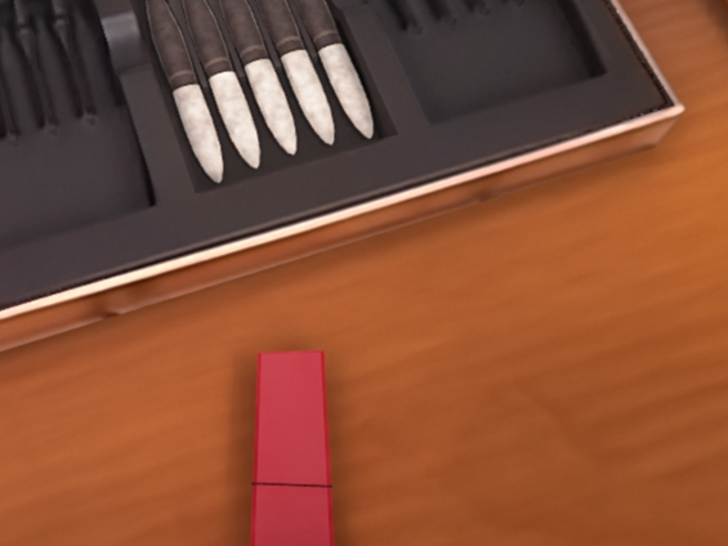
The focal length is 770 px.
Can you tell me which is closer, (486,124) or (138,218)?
(138,218)

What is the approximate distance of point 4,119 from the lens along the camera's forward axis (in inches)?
9.08

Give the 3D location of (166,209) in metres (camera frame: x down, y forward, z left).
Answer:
(-0.018, 0.212, 0.055)

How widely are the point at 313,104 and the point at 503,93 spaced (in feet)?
0.195

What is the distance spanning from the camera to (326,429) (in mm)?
191

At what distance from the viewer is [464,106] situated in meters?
0.247

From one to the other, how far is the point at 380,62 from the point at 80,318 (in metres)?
0.117

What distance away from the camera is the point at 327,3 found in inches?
10.16

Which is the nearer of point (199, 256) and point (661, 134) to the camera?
point (199, 256)

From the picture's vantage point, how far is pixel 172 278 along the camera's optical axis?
0.211 meters

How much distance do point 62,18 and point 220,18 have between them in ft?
0.165

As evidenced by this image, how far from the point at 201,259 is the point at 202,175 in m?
0.033

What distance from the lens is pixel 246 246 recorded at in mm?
211

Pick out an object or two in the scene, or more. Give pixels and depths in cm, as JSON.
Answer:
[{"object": "knife", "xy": [231, 3], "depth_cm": 24.9}, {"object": "square red lipstick tube", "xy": [290, 442], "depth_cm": 18.8}]

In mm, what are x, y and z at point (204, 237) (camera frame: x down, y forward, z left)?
(-10, 210, 44)

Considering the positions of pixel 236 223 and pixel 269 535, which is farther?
pixel 236 223

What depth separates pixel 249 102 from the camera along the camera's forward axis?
0.241 meters

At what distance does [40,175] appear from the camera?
224 millimetres
